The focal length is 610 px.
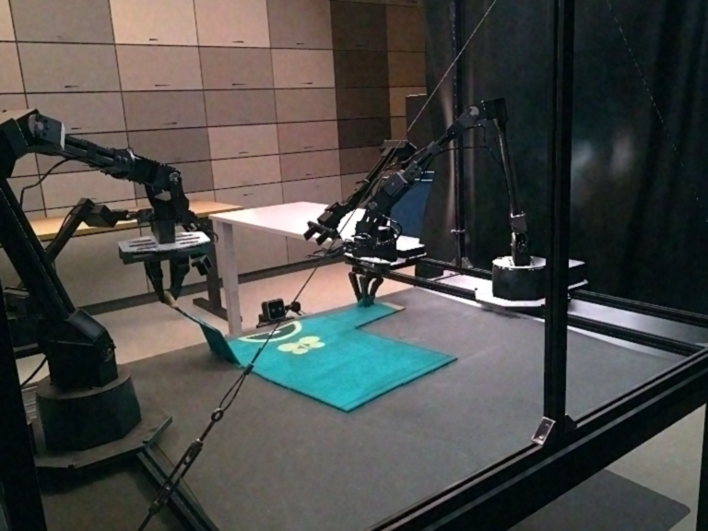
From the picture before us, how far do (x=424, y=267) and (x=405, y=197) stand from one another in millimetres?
601

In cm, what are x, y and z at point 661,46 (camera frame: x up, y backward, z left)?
(42.4, -118.8, -59.5)

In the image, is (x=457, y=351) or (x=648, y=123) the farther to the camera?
(x=648, y=123)

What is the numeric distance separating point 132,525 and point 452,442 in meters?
0.410

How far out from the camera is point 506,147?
1.321 meters

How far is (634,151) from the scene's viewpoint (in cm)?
130.7

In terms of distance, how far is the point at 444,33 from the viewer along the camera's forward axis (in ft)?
5.516

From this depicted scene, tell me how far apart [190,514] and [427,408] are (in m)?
0.392

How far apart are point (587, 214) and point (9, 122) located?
1199 millimetres

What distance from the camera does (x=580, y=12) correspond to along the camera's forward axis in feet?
4.360

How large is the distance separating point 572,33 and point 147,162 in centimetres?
62.9

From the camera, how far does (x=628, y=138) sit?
1.332 m

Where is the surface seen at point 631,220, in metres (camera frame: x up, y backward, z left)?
(0.096, -1.315, -0.593)

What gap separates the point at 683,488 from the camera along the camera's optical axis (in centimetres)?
195.0

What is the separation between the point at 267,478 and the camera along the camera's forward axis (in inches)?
30.31

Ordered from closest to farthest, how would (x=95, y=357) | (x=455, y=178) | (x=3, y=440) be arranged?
(x=3, y=440)
(x=95, y=357)
(x=455, y=178)

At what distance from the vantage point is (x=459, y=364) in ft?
3.576

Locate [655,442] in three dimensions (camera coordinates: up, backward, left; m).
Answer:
(-0.640, -2.227, -1.095)

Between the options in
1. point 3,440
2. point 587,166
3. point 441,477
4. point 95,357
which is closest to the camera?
point 3,440

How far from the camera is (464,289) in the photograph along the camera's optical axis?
1.501 metres

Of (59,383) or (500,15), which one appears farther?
(500,15)

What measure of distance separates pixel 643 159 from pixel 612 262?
23.7 centimetres

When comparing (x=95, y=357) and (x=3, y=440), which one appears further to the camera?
(x=95, y=357)
